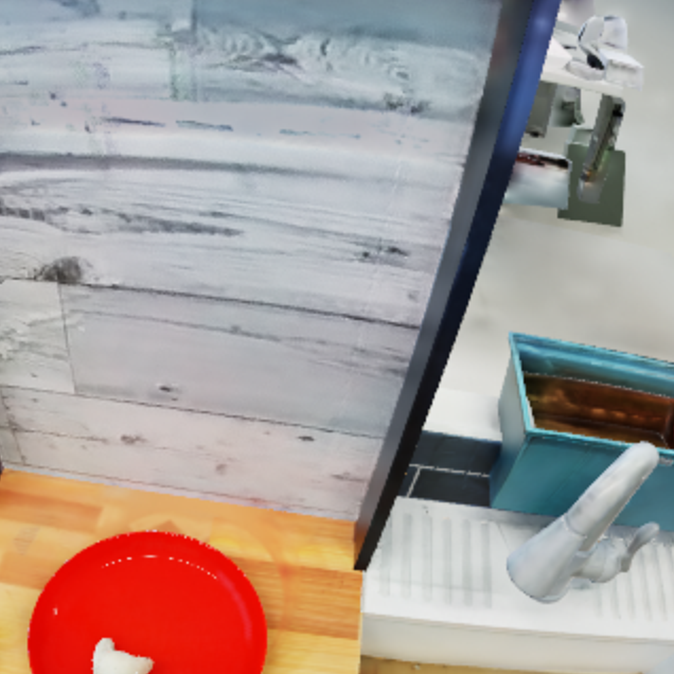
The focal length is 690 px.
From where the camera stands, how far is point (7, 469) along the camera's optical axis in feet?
1.87

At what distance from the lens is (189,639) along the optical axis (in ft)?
1.59

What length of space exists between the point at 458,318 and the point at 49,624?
14.95 inches

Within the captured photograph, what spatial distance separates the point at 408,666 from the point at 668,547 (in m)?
0.29

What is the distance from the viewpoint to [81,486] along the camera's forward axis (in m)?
0.57

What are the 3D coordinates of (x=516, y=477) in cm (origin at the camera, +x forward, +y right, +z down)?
(52.5, 14.2, 10.6)

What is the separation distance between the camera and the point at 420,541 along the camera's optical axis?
58.5 centimetres

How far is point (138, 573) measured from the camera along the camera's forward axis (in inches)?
20.41

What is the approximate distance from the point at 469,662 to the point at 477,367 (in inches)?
40.64

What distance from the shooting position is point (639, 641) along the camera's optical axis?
0.55 metres

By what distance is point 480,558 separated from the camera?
1.908ft

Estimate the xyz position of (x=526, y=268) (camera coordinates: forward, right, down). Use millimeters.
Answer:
(1907, 535, -200)

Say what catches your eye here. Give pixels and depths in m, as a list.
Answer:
- red plate [213, 636]: 0.490 m
- grey tap [605, 494]: 0.393 m

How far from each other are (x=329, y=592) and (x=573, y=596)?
0.22 metres

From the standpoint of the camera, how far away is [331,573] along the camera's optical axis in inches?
21.70
